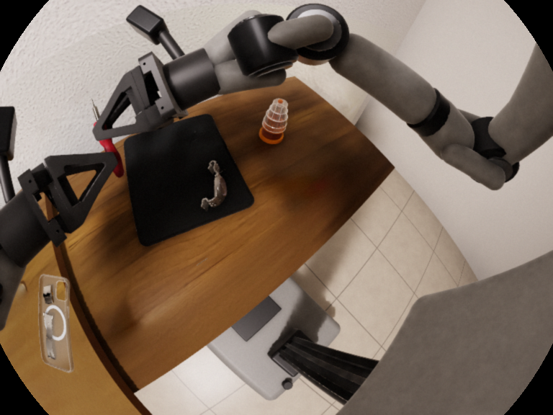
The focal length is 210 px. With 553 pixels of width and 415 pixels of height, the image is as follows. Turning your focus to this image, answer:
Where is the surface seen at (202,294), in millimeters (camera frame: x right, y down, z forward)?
(-112, 131, 289)

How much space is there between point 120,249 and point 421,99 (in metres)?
0.469

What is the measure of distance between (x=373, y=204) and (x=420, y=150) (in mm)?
638

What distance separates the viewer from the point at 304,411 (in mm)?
729

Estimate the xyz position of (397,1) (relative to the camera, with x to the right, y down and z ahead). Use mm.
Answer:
(615, -1046, 577)

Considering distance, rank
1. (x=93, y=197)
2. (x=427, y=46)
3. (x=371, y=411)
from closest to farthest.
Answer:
(x=371, y=411) → (x=93, y=197) → (x=427, y=46)

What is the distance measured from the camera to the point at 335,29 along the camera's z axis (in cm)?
14.4

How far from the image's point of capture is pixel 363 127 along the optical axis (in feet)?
5.611

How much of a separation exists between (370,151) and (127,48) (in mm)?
644

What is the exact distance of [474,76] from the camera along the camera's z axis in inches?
29.56

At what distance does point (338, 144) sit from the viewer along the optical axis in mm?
506

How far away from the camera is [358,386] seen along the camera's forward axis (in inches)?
9.73

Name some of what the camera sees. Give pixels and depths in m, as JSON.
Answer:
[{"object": "watch", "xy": [215, 202], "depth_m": 0.339}, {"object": "clear phone case", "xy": [60, 314], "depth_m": 0.178}]

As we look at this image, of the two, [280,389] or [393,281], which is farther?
[393,281]

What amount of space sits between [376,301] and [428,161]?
1.165 m

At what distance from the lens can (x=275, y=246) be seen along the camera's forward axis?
0.350 m

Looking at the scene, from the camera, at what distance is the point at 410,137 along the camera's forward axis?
1409mm

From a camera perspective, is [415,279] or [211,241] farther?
[415,279]
